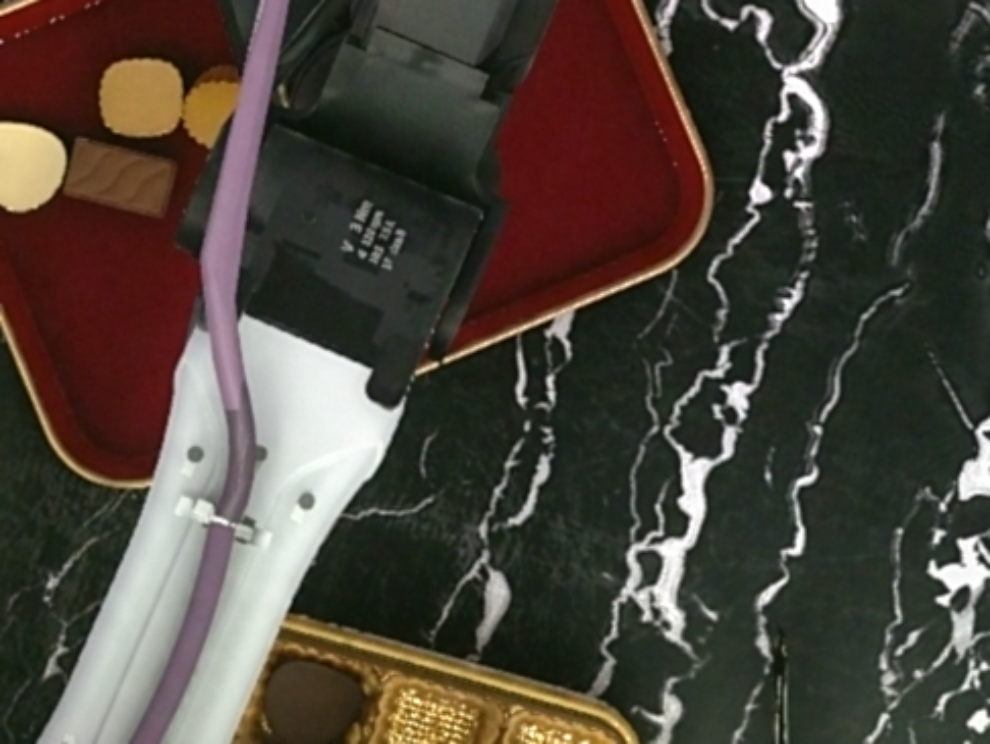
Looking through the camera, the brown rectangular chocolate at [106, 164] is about 6 feet away.
